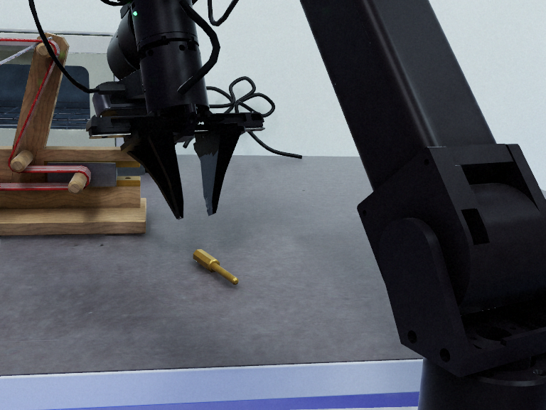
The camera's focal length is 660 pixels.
The spot at x=438, y=305 sits twenty-eight centimetres from the camera.
The image puts the grey metal bracket seen at x=107, y=171 at a depth of seventy centimetres.
The distance from the spot at x=438, y=305 to the warp seen at x=19, y=140 is fifty centimetres.
By my estimate, the warp seen at x=19, y=140 is sixty-five centimetres from the camera.
The depth at the pin seen at x=208, y=259 is fifty-eight centimetres.
The distance from the camera to the spot at x=268, y=228 is seventy-two centimetres.
The image puts the spot at x=337, y=82 at a depth of thirty-five centimetres.
By my estimate, the spot at x=210, y=366 is forty-one centimetres from the camera.
